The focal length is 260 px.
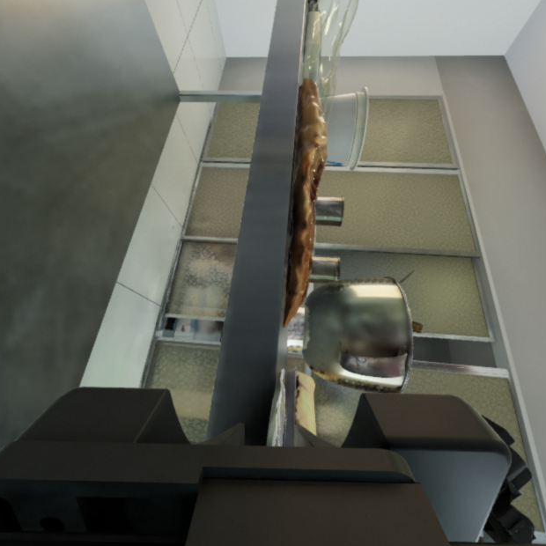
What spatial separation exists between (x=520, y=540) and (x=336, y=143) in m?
0.742

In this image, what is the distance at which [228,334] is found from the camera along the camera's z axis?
17.9cm

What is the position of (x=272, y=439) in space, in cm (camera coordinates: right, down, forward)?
(0.0, 8.0, 12.7)

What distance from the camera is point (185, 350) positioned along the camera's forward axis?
1.593 m

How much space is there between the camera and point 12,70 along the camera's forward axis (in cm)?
55.2

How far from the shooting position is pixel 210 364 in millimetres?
1556

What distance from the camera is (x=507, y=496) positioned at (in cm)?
49.9

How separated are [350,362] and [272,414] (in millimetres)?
252

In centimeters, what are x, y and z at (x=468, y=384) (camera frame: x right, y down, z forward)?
(108.5, 61.2, 143.7)

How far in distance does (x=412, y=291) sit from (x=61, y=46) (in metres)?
1.933

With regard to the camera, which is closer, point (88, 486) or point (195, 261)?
point (88, 486)

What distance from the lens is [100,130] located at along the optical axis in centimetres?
80.5

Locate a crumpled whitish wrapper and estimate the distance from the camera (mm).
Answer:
(273, 434), 128 mm

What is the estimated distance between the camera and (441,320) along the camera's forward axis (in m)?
1.616

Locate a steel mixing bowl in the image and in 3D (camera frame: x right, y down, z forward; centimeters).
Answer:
(334,321), at (10.2, 8.0, 42.6)

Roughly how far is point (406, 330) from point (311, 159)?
0.307m

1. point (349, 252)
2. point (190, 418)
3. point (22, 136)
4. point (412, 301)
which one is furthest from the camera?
point (349, 252)

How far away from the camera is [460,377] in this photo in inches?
57.16

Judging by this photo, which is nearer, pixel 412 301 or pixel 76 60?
pixel 76 60
